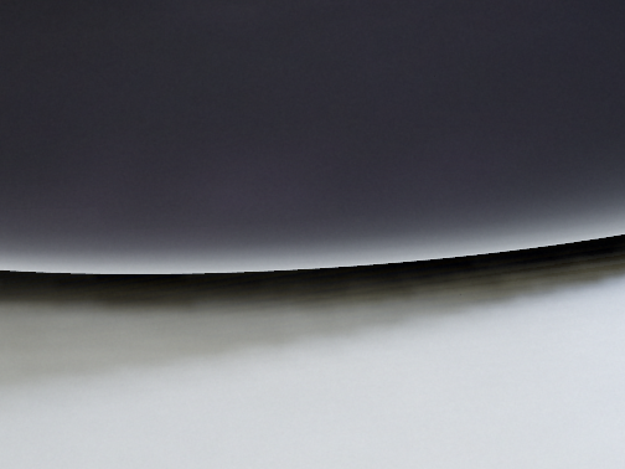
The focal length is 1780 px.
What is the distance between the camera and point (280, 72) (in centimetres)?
17.2

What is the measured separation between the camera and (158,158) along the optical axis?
0.587 feet

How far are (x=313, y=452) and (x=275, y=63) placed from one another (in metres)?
0.041

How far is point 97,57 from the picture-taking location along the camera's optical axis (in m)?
0.173

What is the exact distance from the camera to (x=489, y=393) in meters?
0.161

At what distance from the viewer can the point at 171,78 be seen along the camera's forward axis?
17.3 centimetres

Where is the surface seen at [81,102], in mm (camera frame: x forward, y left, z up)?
(176, 23, 13)

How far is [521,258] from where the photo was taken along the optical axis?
206mm

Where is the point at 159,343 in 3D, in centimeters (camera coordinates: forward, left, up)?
(18.4, 1.6, -1.1)

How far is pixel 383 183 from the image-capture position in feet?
0.594

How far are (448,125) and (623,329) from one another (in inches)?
1.05

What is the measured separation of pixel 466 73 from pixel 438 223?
0.021m

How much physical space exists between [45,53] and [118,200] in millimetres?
18

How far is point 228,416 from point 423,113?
0.037 m

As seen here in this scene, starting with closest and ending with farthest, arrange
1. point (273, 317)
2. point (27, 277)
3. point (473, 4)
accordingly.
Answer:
point (473, 4), point (273, 317), point (27, 277)

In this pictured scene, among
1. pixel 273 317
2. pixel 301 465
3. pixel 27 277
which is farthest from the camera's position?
pixel 27 277

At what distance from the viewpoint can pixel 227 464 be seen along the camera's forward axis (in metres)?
0.149

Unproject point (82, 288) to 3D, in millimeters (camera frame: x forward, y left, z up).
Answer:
(207, 27, -6)

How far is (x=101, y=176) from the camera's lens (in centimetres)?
18.2

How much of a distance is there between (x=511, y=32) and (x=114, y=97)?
1.55 inches

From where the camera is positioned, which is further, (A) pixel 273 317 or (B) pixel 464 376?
(A) pixel 273 317

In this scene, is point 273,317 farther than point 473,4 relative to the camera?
Yes

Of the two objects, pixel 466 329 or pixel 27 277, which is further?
pixel 27 277
